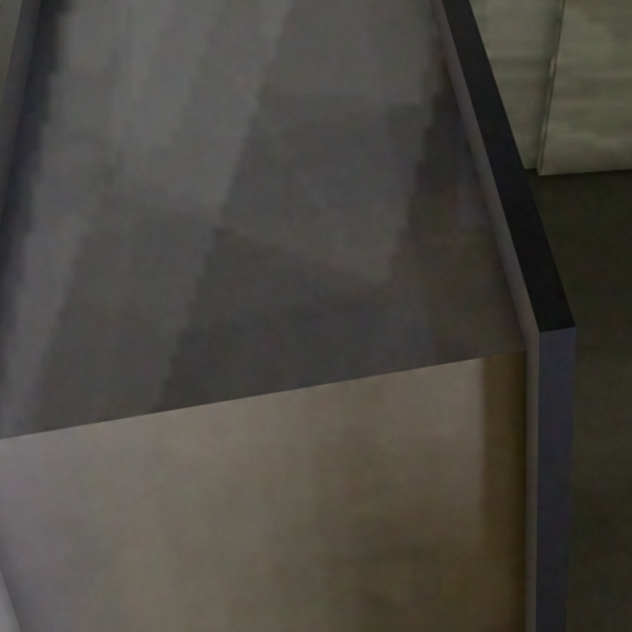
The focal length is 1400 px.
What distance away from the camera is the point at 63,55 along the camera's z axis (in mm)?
112

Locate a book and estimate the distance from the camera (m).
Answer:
[253, 269], 0.086 m

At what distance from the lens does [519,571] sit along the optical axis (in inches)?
3.41

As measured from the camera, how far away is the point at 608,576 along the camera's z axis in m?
0.442

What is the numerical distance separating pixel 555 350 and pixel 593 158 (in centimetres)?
49.1

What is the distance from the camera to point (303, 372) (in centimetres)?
7.8

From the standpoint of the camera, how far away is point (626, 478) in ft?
1.526

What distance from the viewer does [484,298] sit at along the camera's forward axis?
80 mm

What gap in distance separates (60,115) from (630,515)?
1.249ft

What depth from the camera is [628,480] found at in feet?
1.524

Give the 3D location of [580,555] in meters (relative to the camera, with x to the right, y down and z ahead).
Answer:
(0.085, 0.077, 0.447)

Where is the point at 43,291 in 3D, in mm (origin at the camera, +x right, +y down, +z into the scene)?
(-17, -2, 88)

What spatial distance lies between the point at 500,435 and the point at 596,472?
399mm

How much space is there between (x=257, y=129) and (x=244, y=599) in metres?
0.033

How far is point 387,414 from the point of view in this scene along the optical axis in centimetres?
7.8
